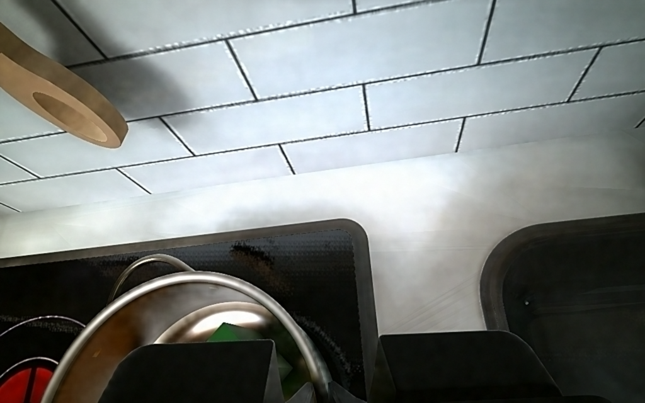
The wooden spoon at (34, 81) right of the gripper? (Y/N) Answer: N
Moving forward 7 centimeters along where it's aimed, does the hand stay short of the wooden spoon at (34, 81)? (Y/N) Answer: N
